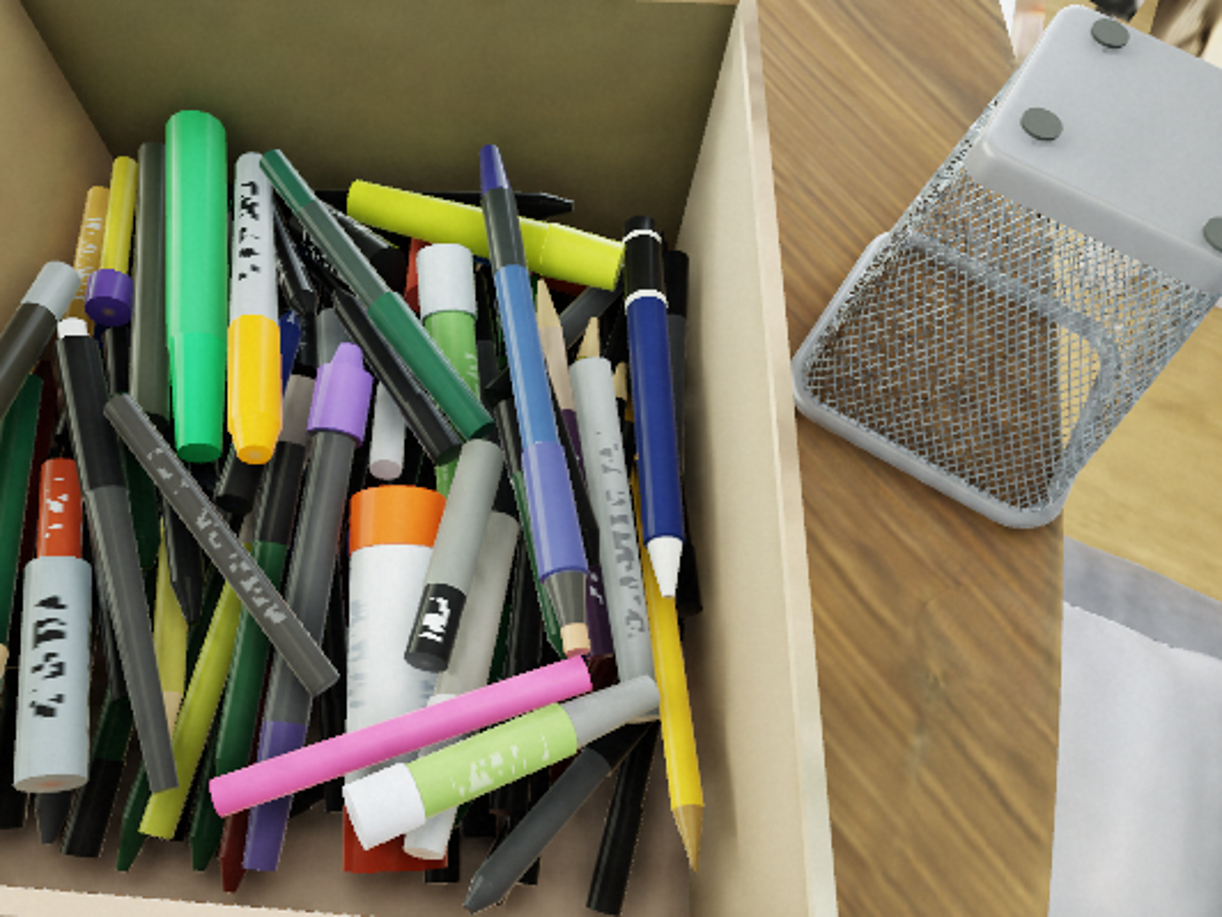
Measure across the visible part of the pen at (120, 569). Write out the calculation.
Physical span ≈ 12.3 cm
Edges: (70, 319), (165, 792)
Span in the image = √((165 - 70)² + (792 - 319)²) = 482 px
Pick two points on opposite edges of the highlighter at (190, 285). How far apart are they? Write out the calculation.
Physical span ≈ 1.5 cm
Edges: (168, 286), (227, 285)
Span in the image = √((227 - 168)² + (286 - 285)²) = 59 px
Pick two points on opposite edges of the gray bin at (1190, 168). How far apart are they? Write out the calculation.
Physical span ≈ 8.3 cm
Edges: (937, 172), (1173, 356)
Span in the image = √((1173 - 937)² + (356 - 172)²) = 299 px
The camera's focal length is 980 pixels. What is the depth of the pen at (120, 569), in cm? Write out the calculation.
Distance from the camera = focal length × physical span / span in the image = 980 × 12.3 / 482 = 25.0 cm
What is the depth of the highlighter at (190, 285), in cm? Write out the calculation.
Distance from the camera = focal length × physical span / span in the image = 980 × 1.5 / 59 = 24.9 cm
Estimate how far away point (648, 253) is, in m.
0.292
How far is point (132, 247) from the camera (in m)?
0.290
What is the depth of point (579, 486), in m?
0.253
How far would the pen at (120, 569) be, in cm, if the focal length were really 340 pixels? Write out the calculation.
Distance from the camera = focal length × physical span / span in the image = 340 × 12.3 / 482 = 8.7 cm
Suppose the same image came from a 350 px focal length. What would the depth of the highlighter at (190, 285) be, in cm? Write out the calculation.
Distance from the camera = focal length × physical span / span in the image = 350 × 1.5 / 59 = 8.9 cm
